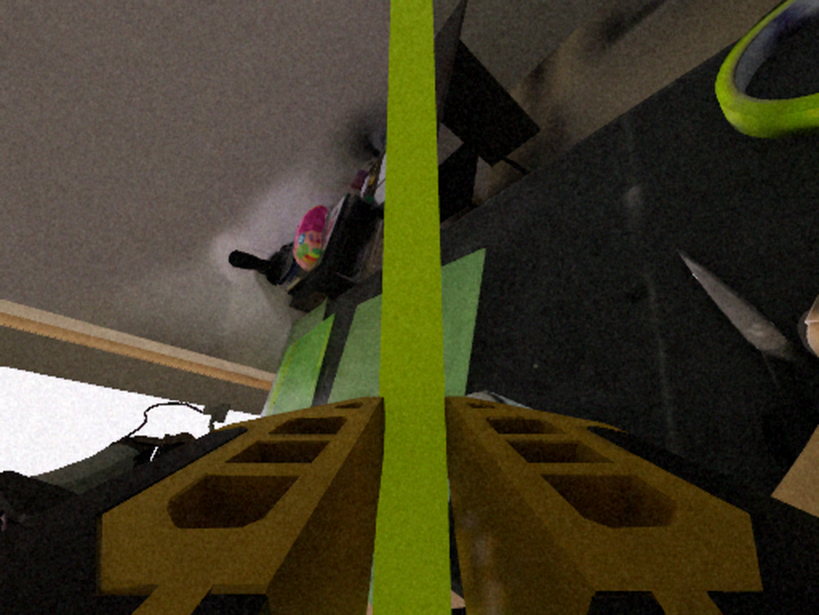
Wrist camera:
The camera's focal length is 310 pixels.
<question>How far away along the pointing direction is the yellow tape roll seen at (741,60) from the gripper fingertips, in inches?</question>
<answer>Approx. 6 inches.</answer>
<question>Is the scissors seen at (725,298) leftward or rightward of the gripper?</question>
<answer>Right.</answer>
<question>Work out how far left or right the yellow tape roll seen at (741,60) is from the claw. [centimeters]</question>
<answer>20 centimeters right.</answer>
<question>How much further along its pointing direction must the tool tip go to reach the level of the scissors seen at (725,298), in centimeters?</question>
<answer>Approx. 9 centimeters.</answer>
